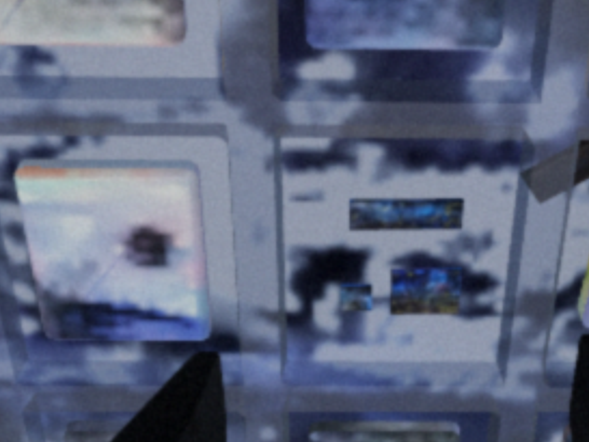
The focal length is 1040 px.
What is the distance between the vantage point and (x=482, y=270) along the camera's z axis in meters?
0.161

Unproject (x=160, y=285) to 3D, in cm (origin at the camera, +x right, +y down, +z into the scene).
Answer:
(-2.0, 1.0, 16.1)

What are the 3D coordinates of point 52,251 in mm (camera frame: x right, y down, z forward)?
(-36, 4, 158)

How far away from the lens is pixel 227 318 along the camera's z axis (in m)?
0.168

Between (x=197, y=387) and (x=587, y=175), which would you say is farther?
(x=587, y=175)

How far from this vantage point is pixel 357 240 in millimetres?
159

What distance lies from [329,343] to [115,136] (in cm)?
4.9

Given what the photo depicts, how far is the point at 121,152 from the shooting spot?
0.497ft

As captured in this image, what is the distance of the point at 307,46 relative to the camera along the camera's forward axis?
0.462 ft

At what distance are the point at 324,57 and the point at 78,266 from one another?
5.0 cm

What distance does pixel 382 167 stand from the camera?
0.495ft

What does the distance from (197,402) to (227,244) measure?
50 mm

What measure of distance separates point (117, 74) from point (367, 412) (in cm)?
7.4

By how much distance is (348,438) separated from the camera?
17.8cm

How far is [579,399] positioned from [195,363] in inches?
1.83

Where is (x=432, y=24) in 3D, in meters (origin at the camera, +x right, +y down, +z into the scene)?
(0.018, -0.026, 0.135)

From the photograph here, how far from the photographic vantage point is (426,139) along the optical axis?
0.486 feet

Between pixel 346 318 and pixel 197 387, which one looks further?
pixel 346 318

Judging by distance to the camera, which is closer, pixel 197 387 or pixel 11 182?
pixel 197 387

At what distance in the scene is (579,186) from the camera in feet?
0.497

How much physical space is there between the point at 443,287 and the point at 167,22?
0.197 feet
